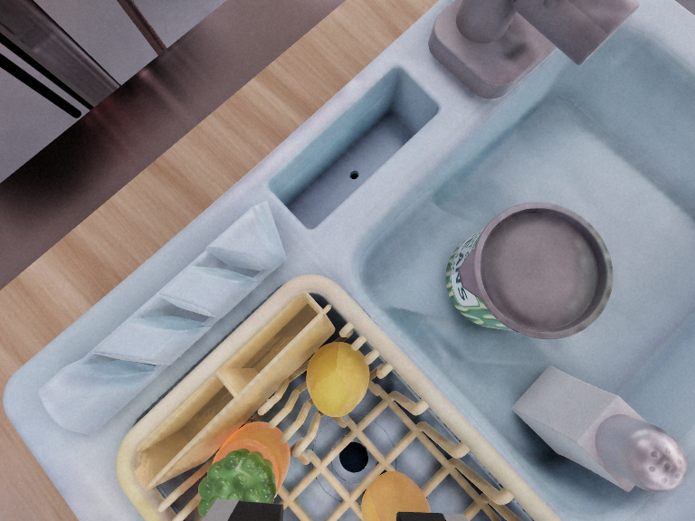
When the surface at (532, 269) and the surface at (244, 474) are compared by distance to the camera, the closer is the surface at (244, 474).
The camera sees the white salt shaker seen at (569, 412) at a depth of 16.8 centimeters.
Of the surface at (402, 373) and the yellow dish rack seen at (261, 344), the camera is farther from the yellow dish rack seen at (261, 344).
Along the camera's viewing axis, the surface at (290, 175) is 18.4 centimeters out.
